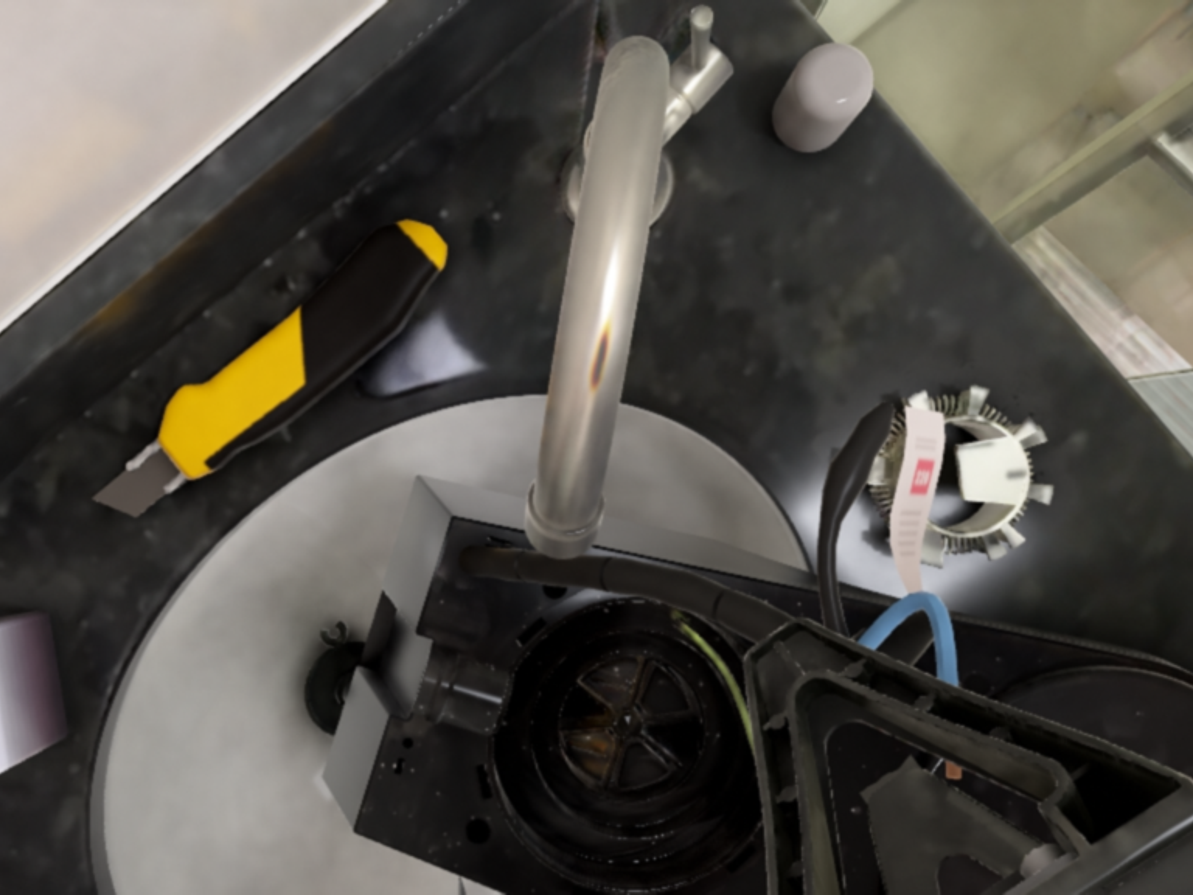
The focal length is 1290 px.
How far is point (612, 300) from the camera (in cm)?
29.7
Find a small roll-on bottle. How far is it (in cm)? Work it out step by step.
Location: (822, 73)
Edges: (792, 72), (850, 121)
Size in the image = √((850 - 792)² + (121 - 72)²) = 76 px
Actual size ≈ 2.8 cm
Distance = focal length × actual size / size in the image = 1290 × 2.8 / 76 = 47.5 cm
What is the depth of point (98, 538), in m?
0.55
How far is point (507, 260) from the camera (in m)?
0.53
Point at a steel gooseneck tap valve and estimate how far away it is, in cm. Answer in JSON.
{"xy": [688, 83], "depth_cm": 47.2}
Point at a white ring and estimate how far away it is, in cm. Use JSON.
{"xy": [998, 466], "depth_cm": 47.5}
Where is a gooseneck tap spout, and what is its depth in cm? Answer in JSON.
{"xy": [601, 296], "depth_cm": 29.6}
